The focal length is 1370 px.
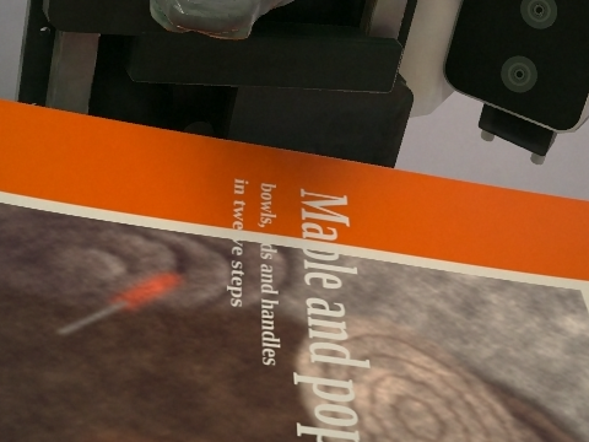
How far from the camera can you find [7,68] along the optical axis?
858mm

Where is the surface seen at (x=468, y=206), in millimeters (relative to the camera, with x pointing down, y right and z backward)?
(-3, 36, -279)

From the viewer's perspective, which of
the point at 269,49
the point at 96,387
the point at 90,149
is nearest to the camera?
the point at 96,387

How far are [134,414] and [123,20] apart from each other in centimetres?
13.9

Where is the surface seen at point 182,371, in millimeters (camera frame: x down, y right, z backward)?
(23, -17, -213)

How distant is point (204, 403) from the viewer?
0.678ft

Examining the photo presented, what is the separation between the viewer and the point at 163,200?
25.7cm

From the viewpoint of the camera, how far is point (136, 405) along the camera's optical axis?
0.20m

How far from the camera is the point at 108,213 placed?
0.25 meters

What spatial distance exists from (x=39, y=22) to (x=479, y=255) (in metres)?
0.12

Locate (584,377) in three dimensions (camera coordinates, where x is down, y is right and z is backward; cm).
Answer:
(2.7, 5.0, -23.5)

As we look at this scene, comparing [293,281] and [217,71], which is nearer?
[293,281]

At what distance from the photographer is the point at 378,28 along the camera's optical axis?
34.8cm

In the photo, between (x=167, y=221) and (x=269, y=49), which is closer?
(x=167, y=221)

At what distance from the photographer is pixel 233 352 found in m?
0.22

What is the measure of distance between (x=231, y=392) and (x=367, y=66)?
154 millimetres

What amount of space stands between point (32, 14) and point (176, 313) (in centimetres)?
12.0

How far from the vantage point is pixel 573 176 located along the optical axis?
0.86 meters

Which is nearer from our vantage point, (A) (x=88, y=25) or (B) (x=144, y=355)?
(B) (x=144, y=355)

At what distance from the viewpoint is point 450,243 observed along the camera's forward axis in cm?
26.5

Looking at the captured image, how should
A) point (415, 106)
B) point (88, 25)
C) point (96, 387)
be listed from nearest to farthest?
point (96, 387) → point (88, 25) → point (415, 106)

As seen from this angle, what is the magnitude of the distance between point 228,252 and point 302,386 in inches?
1.57

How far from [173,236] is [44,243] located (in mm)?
24
